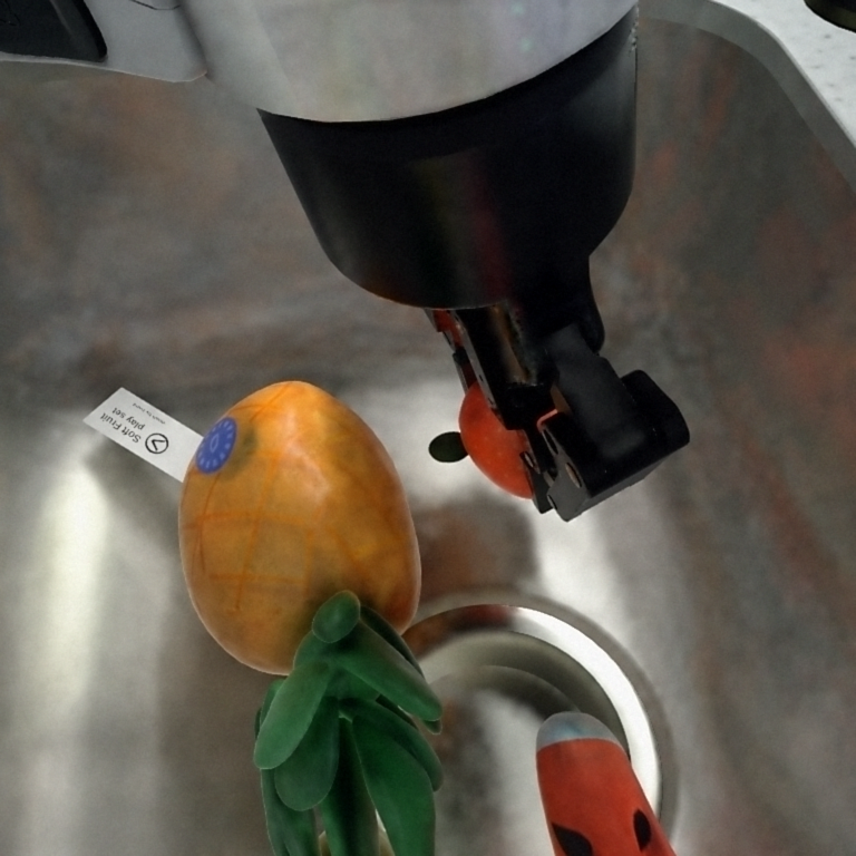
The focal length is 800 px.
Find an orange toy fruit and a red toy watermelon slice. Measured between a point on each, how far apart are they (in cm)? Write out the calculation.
Orange toy fruit: pixel (329, 620), depth ≈ 20.4 cm
Red toy watermelon slice: pixel (604, 799), depth ≈ 20.8 cm
Difference in the image plane ≈ 8.6 cm
Depth difference = 20.8 − 20.4 = 0.4 cm
Total distance = √(difference in the image plane² + depth difference²) = √(8.6² + 0.4²) = 8.6 cm
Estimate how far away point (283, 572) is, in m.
0.23
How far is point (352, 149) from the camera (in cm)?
13.3
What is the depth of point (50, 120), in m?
0.27
